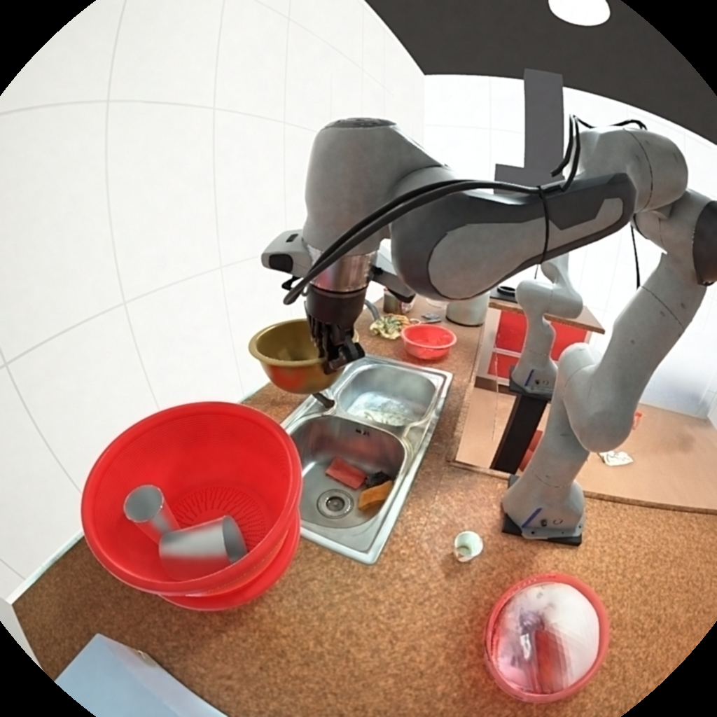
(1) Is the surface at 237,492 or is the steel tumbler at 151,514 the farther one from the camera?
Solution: The surface at 237,492
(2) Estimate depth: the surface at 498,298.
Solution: ~200.1 cm
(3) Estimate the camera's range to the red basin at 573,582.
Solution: ~35.7 cm
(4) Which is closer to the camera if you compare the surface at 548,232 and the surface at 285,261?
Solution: The surface at 548,232
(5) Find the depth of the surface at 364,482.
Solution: ~92.5 cm
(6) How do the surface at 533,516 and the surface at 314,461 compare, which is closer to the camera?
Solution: The surface at 533,516
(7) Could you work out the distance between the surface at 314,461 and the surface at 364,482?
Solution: ~18.5 cm
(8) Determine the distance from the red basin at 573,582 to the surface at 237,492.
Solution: ~69.7 cm
